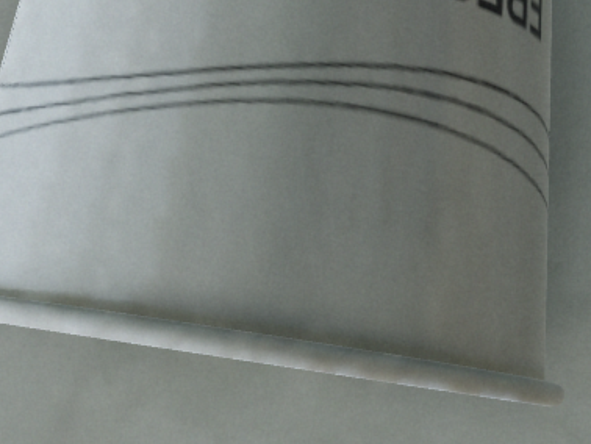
Q1. How far are the white cup at [171, 116] and the spot at [440, 172] from each other? Reply in plain English.
A1. The estimated distance from the spot at [440, 172] to the white cup at [171, 116] is 27 millimetres.

Q2. Depth to the white cup at [171, 116], please. Reply in plain English.
A2. Looking through the camera, the white cup at [171, 116] is about 133 millimetres away.

Q3. the depth at the spot at [504, 160]? Reply in plain English.
A3. The picture puts the spot at [504, 160] at a depth of 143 millimetres.

Q4. If you stretched a string from the spot at [488, 374] straight to the spot at [186, 82], how long would it be? Reply in plain English.
A4. The distance separating the spot at [488, 374] and the spot at [186, 82] is roughly 40 millimetres.

Q5. distance camera the spot at [488, 374]
Reply in plain English.
A5. The camera is separated from the spot at [488, 374] by 135 millimetres.

Q6. Say the depth of the spot at [440, 172]. Reply in plain English.
A6. The spot at [440, 172] has a depth from the camera of 136 millimetres.

Q7. Tell me how far it is between the spot at [85, 236] and the spot at [52, 193]. Reply in plain English.
A7. Measured point to point, the spot at [85, 236] and the spot at [52, 193] are 7 millimetres apart.

Q8. Depth estimate for the spot at [85, 236], please. Reply in plain English.
A8. In this image, the depth of the spot at [85, 236] is roughly 132 millimetres.

